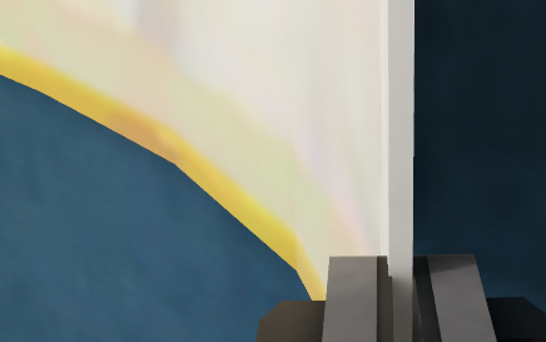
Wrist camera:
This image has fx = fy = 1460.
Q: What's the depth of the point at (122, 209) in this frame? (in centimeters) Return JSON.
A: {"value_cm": 30.7}
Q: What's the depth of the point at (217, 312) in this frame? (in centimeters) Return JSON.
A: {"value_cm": 29.6}
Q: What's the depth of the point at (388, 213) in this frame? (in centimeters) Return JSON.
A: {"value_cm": 14.5}
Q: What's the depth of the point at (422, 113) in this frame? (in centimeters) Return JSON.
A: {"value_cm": 24.1}
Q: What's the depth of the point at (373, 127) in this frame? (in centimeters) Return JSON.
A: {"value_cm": 18.6}
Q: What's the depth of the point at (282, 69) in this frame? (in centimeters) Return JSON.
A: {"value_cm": 22.9}
